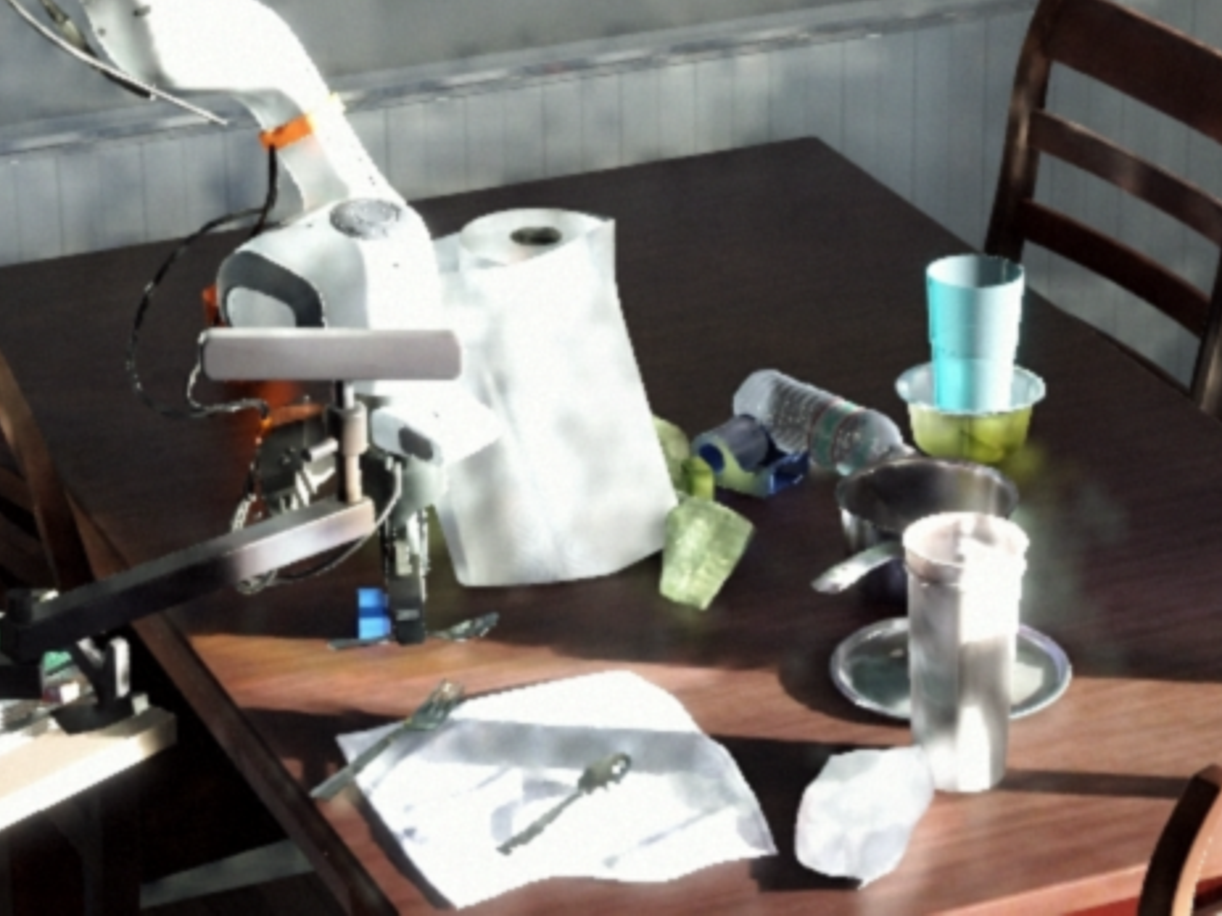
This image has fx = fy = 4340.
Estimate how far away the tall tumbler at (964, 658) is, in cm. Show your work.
Physical span: about 21.3 cm
Edges: (964, 512), (964, 791)
Apparent span = 791 - 512 = 279 px
Depth = focal length * physical span / apparent span = 4340 * 21.3 / 279 = 331.3 cm
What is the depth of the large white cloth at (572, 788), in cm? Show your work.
Physical span: about 27.6 cm
Edges: (390, 829), (727, 754)
Apparent span = sqrt((727 - 390)^2 + (829 - 754)^2) = 345 px
Depth = focal length * physical span / apparent span = 4340 * 27.6 / 345 = 347.2 cm
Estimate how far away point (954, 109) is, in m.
4.726
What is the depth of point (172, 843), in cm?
392.9
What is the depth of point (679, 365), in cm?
407.5
